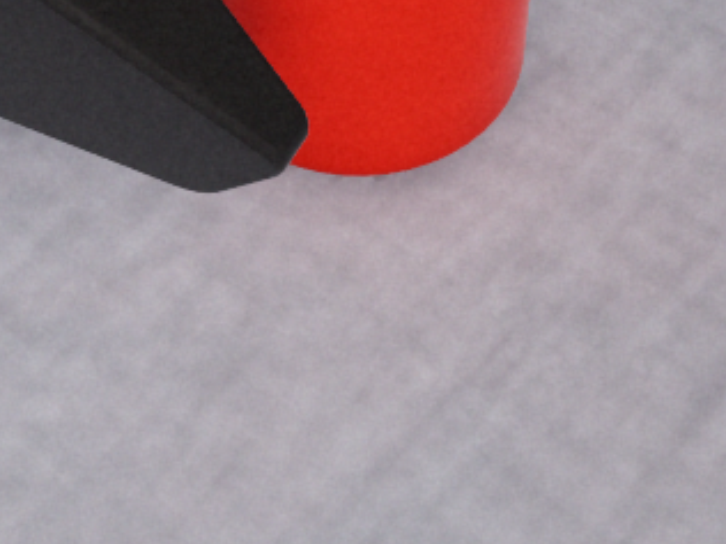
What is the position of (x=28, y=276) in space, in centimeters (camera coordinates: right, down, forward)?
(-2.7, 0.0, 13.9)

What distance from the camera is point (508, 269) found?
0.14 metres

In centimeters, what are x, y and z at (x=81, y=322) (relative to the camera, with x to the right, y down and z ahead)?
(-2.2, 0.4, 13.7)

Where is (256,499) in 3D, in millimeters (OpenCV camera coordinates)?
(-8, 16, 128)

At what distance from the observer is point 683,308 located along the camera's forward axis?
0.449ft

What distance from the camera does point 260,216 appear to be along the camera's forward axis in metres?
0.14

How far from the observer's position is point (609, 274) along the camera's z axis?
13.9cm

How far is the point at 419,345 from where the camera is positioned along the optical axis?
0.14m

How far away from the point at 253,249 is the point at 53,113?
1.47 inches

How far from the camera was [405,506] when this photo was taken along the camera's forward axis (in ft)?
0.42

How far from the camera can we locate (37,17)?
0.09 metres

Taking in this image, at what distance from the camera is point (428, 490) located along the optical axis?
129 mm

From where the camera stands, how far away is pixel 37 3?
0.09m
